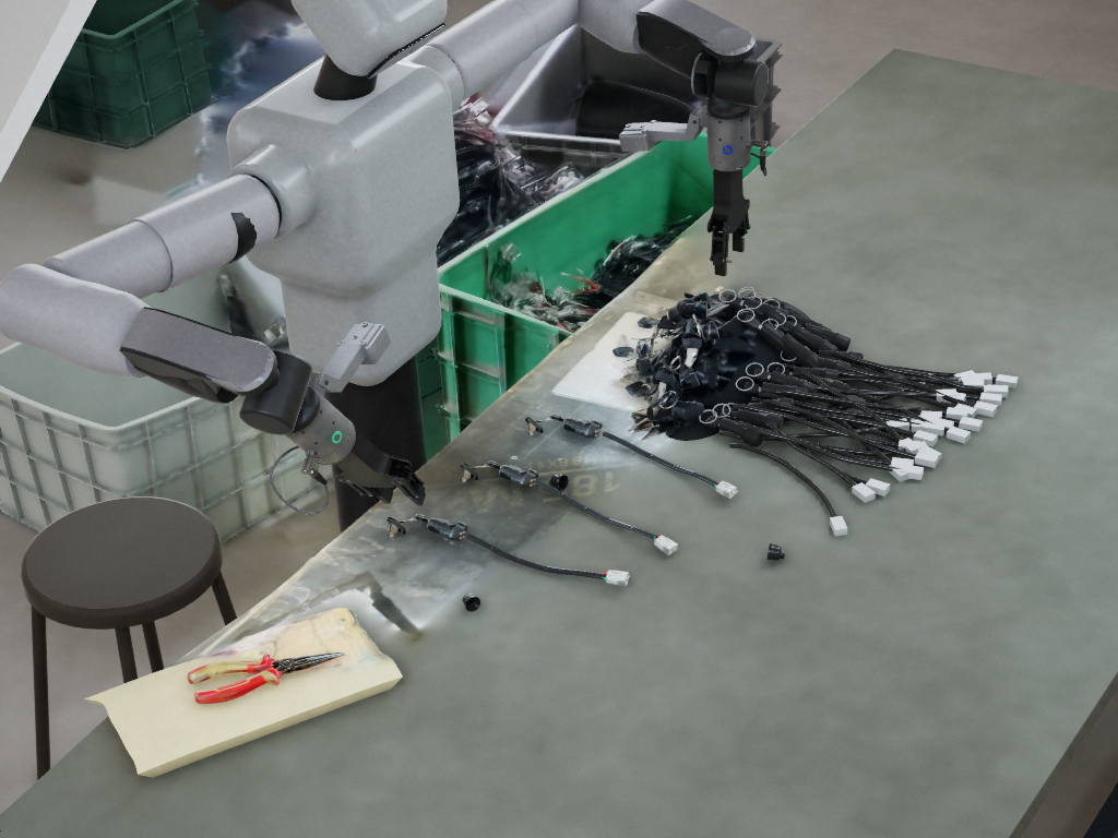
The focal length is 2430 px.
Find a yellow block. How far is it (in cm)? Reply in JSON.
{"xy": [190, 729], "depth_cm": 260.6}
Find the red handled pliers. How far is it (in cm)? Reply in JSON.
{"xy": [265, 665], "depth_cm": 267.3}
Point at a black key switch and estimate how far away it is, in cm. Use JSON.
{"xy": [447, 529], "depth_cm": 289.4}
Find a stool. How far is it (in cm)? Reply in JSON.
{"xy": [127, 550], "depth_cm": 364.2}
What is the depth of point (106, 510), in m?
3.734
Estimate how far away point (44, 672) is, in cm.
373.6
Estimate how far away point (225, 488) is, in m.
4.337
